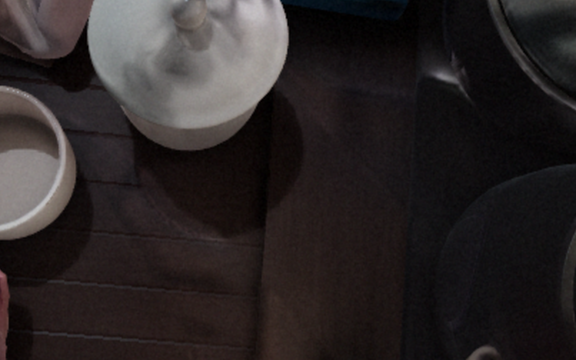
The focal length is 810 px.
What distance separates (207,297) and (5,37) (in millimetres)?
186

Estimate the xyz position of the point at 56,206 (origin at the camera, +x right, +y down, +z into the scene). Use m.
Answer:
(-0.123, 0.014, 0.429)

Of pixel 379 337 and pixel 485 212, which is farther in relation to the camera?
pixel 379 337

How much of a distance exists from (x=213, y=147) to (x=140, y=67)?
116 millimetres

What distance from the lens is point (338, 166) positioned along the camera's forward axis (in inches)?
18.71

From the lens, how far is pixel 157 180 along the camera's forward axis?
468 mm

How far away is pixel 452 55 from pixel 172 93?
0.185 metres

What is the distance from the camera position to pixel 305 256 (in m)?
0.464

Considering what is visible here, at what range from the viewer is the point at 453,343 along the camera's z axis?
1.402 ft

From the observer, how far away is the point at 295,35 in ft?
1.591

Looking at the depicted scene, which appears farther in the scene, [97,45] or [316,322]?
[316,322]

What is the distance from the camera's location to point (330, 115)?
1.574 ft

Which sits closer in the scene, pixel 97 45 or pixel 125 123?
pixel 97 45

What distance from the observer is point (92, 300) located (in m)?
0.453

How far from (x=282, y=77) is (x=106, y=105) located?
0.105 m

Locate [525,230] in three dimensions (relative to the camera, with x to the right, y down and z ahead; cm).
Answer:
(10.6, 2.2, 36.6)

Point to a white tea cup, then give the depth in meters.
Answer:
(6,170), 0.454 meters

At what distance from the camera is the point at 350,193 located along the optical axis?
1.554ft

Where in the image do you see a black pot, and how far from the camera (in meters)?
[548, 210], 0.359 meters
